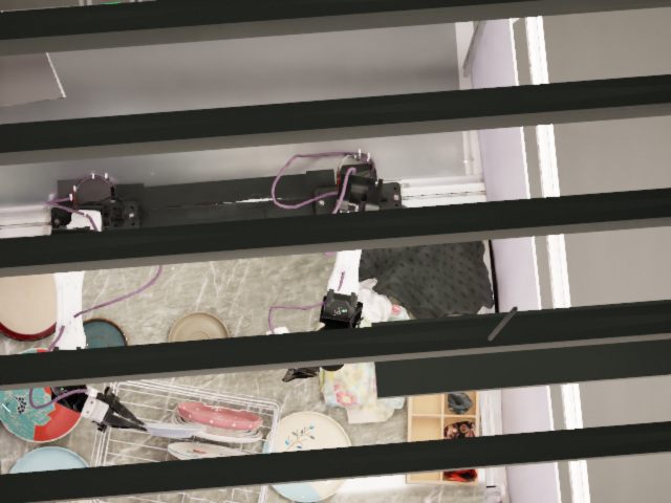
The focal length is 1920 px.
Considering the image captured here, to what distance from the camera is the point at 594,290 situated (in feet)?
17.145

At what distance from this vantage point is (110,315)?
443.4 centimetres

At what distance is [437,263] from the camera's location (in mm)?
4397

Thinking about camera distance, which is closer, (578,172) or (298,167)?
(298,167)

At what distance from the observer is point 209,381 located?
441.3 centimetres

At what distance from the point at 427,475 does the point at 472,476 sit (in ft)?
0.376

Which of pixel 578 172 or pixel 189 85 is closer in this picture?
pixel 189 85

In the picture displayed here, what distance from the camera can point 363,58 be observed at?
4533mm

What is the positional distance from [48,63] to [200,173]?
19.49 inches

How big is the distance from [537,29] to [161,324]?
1.246 m

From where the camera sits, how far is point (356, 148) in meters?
4.498

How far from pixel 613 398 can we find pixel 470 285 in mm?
963

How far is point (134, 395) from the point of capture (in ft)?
14.456

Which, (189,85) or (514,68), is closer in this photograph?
(514,68)

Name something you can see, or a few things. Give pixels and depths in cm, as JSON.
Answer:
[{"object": "pink plate", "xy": [240, 421], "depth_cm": 421.5}]

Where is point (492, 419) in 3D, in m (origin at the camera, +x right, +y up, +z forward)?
(0.361, -0.387, 4.421)

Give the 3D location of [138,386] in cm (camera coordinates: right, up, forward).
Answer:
(-44.9, -30.8, 438.4)

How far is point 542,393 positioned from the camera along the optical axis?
362.7 cm
